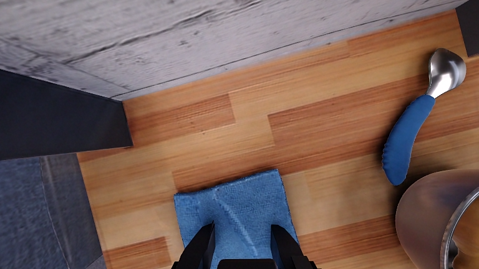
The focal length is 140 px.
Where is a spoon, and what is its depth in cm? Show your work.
Pixel: (448, 67)
Edge pixels: (388, 179), (455, 53)
Apparent size = √((455 - 388)² + (179 - 53)²) = 143 px
Physical size ≈ 12.1 cm
Distance from the camera = focal length × physical size / apparent size = 140 × 12.1 / 143 = 11.8 cm
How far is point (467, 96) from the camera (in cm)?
13.3
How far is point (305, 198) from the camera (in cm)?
13.9
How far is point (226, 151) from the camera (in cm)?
14.1
